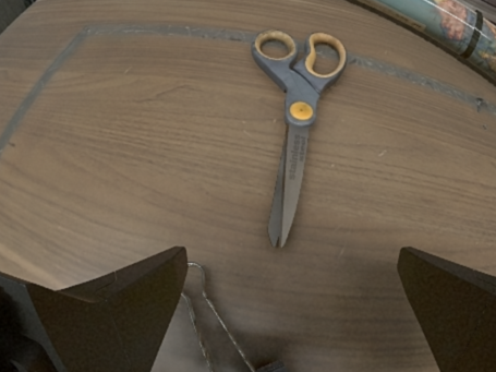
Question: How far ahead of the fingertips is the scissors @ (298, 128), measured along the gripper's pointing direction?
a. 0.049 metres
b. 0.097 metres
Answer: b. 0.097 metres

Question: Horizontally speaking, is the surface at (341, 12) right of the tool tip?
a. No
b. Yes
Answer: b. Yes

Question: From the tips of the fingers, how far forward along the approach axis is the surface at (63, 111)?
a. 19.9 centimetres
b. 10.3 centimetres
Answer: b. 10.3 centimetres

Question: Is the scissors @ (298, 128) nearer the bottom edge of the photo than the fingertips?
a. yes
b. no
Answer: b. no

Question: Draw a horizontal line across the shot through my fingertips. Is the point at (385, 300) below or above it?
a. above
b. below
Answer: b. below

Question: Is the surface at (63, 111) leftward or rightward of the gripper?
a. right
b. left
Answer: b. left

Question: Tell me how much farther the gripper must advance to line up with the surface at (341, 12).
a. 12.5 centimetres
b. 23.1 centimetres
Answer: b. 23.1 centimetres

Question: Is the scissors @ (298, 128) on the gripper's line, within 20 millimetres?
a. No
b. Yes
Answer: a. No

